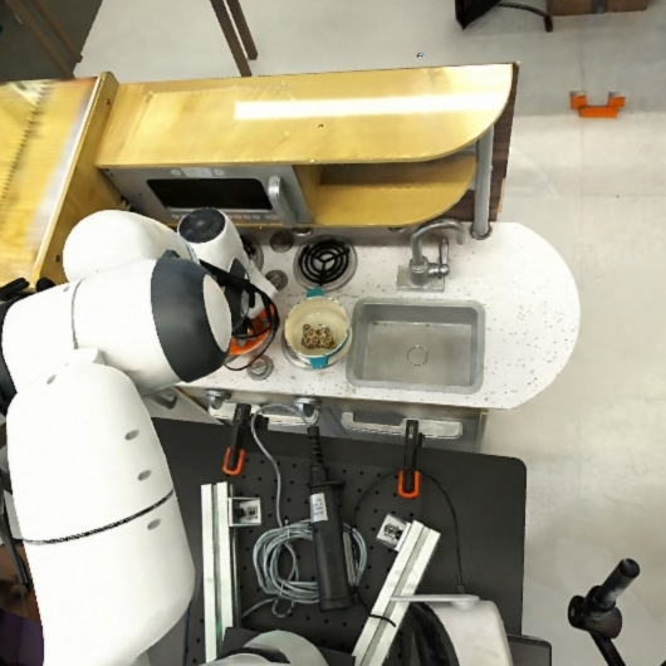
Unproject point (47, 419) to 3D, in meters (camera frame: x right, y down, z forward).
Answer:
(-0.191, 0.057, 0.418)

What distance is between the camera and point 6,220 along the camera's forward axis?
929 millimetres

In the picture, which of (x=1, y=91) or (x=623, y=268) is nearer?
(x=1, y=91)

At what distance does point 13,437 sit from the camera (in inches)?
16.82

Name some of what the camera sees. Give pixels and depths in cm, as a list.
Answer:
- sink (383, 344): 129.2 cm
- tap spout (416, 258): 116.1 cm
- black cylinder (338, 578): 83.6 cm

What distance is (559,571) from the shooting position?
1.533 m

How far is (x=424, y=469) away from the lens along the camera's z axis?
3.036 feet

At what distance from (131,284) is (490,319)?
83.6 cm

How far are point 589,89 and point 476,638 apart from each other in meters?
1.861

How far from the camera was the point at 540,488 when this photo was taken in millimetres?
1610

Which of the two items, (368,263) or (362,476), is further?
(368,263)

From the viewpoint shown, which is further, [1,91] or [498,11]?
[498,11]

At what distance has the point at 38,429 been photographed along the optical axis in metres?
0.417

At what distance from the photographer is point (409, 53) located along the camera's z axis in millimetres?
2231

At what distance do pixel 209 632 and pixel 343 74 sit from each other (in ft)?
2.664

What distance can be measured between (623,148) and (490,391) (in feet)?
3.883

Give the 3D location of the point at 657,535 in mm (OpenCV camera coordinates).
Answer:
(764, 478, 1525)

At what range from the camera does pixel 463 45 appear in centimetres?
220.0
